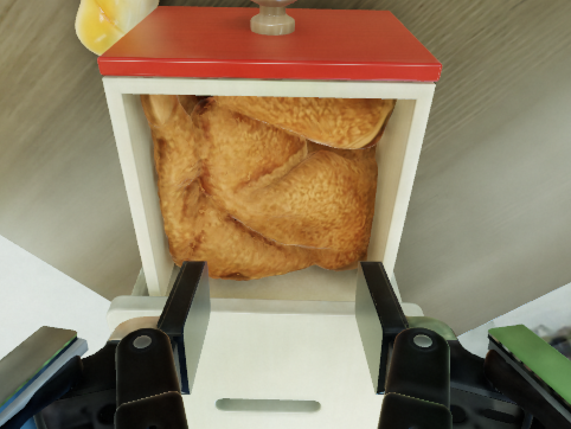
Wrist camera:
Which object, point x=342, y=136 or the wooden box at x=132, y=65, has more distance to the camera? That's point x=342, y=136.
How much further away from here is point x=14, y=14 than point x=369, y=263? by 8.8 cm
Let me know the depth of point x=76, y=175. Looks like 28.3 cm.
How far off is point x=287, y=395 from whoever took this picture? It's roughly 23.4 cm from the lens.
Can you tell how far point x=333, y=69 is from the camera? It's roughly 14.7 cm from the lens.
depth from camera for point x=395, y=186 Around 17.8 cm.
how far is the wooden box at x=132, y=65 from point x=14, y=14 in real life It's about 13.1 cm.
